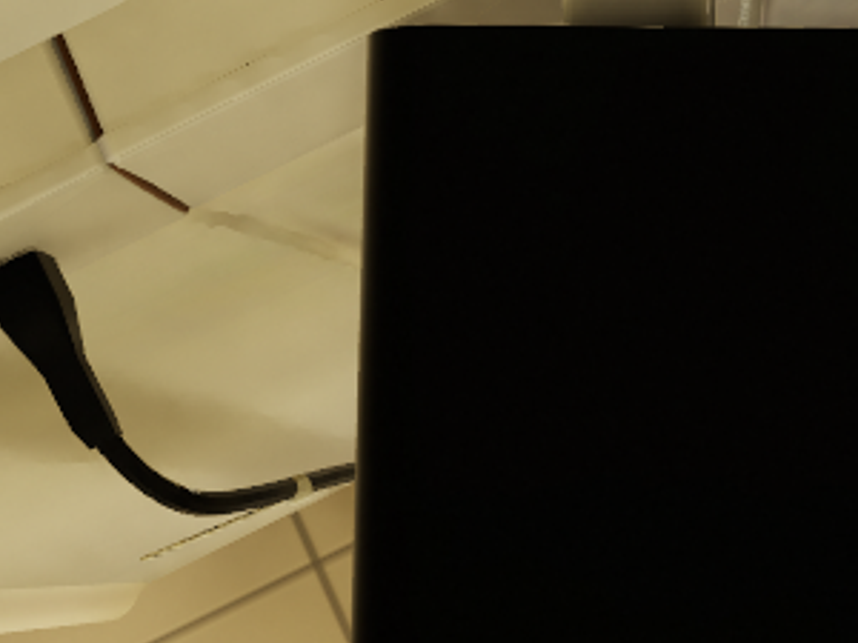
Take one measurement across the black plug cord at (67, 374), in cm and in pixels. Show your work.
Actual size ≈ 4.6 cm
Opposite edges: (10, 260), (100, 438)
Size in pixels = √((100 − 10)² + (438 − 260)²) = 199 px
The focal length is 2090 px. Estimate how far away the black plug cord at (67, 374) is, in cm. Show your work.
Depth = focal length × actual size ÷ size in pixels = 2090 × 4.6 ÷ 199 = 48.3 cm
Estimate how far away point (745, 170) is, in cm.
7.6
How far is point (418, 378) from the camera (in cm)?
7.7
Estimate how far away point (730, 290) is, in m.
0.076
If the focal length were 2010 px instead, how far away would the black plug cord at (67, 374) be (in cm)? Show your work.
Depth = focal length × actual size ÷ size in pixels = 2010 × 4.6 ÷ 199 = 46.5 cm
